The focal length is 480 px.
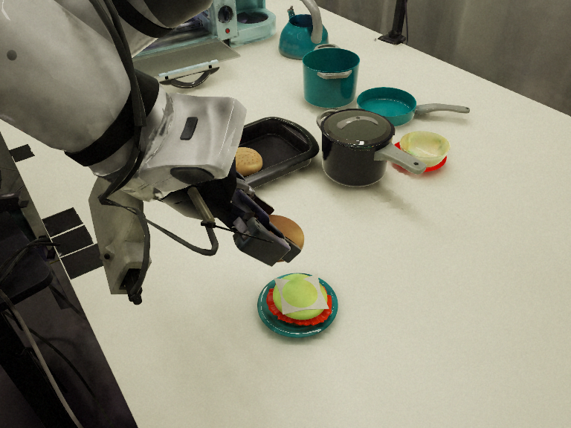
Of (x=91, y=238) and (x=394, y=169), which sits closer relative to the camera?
(x=91, y=238)

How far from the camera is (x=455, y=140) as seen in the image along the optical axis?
87.9 centimetres

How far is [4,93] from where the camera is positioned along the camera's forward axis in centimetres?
29.7

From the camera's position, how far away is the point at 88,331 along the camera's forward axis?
153.3 cm

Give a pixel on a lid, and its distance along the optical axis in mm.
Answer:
[347,123], 748 mm

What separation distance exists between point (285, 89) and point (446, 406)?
733 millimetres

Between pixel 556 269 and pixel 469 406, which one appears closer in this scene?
pixel 469 406

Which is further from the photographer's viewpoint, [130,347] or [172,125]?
[130,347]

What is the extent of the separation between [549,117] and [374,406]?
70.5 cm

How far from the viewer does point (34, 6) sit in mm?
295

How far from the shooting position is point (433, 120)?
934 millimetres

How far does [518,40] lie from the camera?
115.2cm

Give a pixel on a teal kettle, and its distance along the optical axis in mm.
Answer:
[305,39], 1125 mm

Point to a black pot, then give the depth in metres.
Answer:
(342, 163), 0.751 metres

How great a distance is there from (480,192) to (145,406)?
1.883ft

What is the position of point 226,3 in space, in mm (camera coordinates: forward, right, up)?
(1134, -138, 493)

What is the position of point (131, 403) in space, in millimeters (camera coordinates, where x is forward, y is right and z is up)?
(521, -166, -203)

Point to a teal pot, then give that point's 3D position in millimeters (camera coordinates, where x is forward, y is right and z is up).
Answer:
(320,82), at (939, 67, 254)

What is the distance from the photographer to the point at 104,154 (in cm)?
35.1

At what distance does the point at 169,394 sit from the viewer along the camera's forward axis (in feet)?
1.73

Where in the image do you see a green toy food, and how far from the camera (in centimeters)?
(295,293), 58.3 centimeters

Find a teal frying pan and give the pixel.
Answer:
(392,99)

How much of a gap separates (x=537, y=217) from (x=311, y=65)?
1.750 feet
